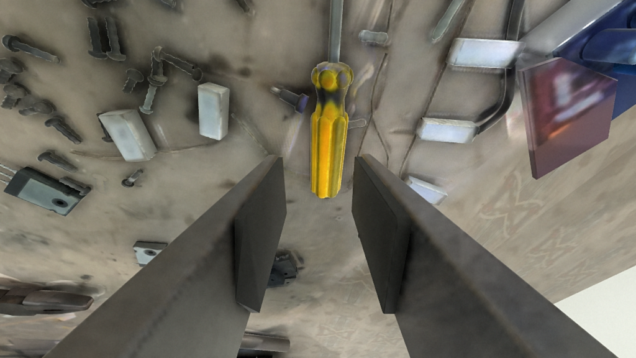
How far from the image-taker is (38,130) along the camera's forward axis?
95 millimetres

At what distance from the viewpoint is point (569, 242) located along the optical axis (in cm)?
22.2

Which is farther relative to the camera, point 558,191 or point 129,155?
point 558,191

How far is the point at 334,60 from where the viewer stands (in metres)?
0.083

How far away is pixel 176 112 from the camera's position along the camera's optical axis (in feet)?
0.320

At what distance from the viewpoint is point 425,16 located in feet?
0.283

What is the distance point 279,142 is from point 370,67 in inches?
2.33

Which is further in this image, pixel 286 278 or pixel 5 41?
pixel 286 278

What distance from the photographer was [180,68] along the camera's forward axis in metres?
0.084

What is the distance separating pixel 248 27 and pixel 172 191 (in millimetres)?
102

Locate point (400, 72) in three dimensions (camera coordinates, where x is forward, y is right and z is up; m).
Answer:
(0.098, 0.040, 0.052)

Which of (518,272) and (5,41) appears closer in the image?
(5,41)

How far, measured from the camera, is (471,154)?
0.438 feet

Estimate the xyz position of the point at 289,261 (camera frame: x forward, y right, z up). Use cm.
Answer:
(16.7, -2.3, -6.9)

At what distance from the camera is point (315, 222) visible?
0.512 feet

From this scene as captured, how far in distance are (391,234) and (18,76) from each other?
0.504 ft

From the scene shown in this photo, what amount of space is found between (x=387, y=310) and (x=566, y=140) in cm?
11.4
